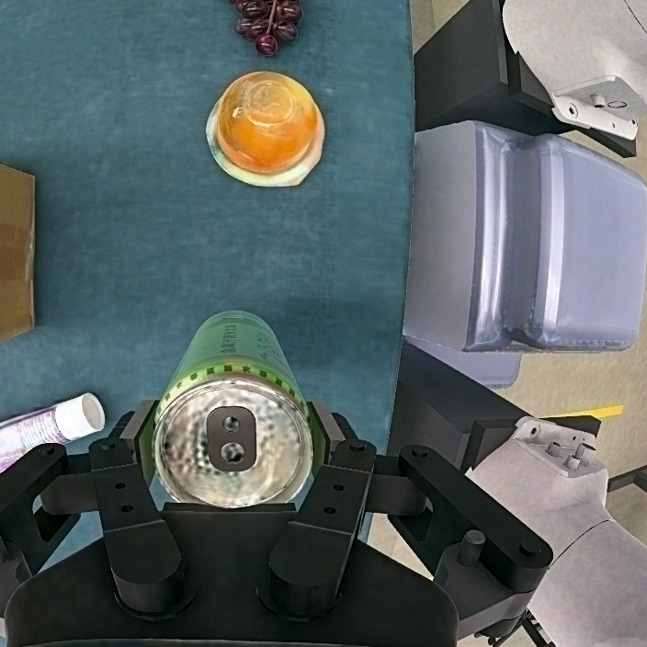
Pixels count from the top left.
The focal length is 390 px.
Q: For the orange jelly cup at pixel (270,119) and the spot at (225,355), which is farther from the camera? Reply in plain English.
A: When the orange jelly cup at pixel (270,119) and the spot at (225,355) are compared by camera distance, the farther is the orange jelly cup at pixel (270,119).
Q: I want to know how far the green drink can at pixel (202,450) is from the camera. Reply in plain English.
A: The z-distance from the camera to the green drink can at pixel (202,450) is 11.9 cm.
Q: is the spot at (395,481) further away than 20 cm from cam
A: No
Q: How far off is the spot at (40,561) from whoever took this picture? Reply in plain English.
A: The scene depth at the spot at (40,561) is 6.8 cm.
